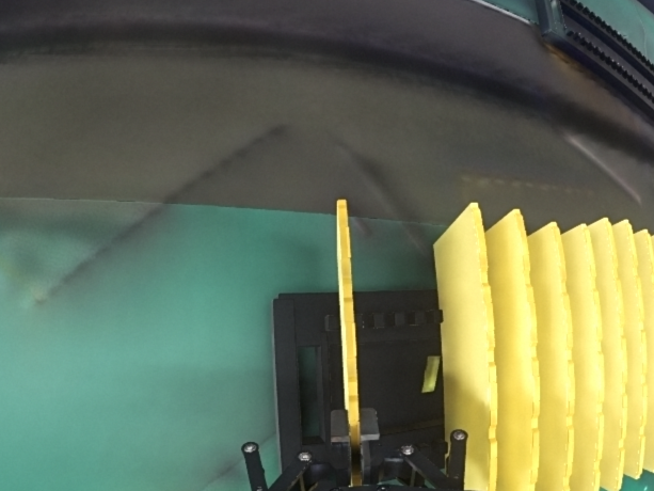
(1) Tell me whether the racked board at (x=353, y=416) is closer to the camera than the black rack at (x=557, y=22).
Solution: yep
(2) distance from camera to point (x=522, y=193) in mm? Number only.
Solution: 382
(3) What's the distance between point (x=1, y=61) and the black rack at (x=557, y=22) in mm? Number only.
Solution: 759
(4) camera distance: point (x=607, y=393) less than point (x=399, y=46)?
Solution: yep
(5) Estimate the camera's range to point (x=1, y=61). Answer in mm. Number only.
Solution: 280
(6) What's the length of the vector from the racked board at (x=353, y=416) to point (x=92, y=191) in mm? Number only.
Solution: 273
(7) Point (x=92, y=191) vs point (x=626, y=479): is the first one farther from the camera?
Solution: nope
